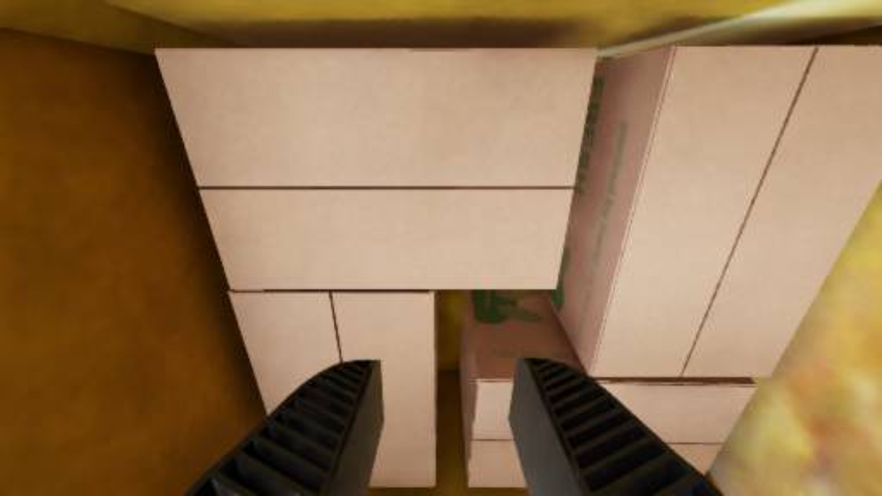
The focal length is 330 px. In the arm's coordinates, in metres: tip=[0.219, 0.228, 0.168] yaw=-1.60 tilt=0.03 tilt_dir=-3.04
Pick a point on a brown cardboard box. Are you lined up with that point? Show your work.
Brown cardboard box: at (490, 128)
Where the gripper would land: (443, 253)
Gap right in the picture ≈ 0.019 m
Gap up in the picture ≈ 0.060 m
Picture right, in the arm's axes = (cos(yaw), sin(yaw)) = (cos(-1.60), sin(-1.60)) = (-0.029, -1.000)
Picture up, in the arm's axes = (-sin(yaw), cos(yaw)) = (1.000, -0.029)
Move = gap right · picture right + gap up · picture up = 0.019 · (-0.029, -1.000) + 0.060 · (1.000, -0.029) = (0.059, -0.021) m
Goal = tip + move = (0.219, 0.228) + (0.059, -0.021) = (0.278, 0.207) m
Length of the move = √(0.059² + (-0.021)²) = 0.063 m
Lined up (within 0.02 m)? 0.063 ≥ 0.02, so no
